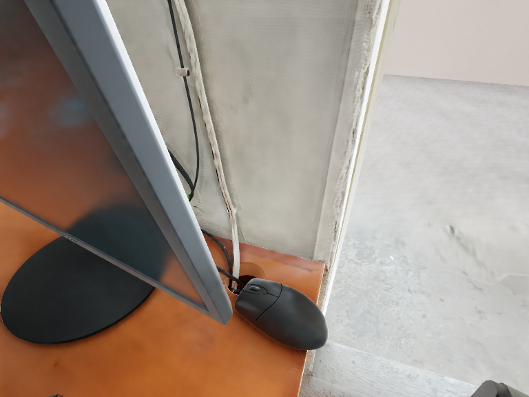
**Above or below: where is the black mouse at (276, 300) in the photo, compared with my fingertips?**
Above

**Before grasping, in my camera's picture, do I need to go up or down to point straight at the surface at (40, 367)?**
Down

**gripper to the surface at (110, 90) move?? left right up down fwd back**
54 millimetres left; 91 millimetres up; 34 millimetres forward

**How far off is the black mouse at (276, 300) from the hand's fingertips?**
221 millimetres

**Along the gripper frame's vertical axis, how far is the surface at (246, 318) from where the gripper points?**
162 millimetres down

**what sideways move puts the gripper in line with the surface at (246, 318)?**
22 millimetres left

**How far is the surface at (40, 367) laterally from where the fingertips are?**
235 millimetres left

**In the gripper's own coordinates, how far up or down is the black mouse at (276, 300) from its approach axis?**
134 millimetres down

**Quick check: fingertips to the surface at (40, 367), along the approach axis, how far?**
129 millimetres

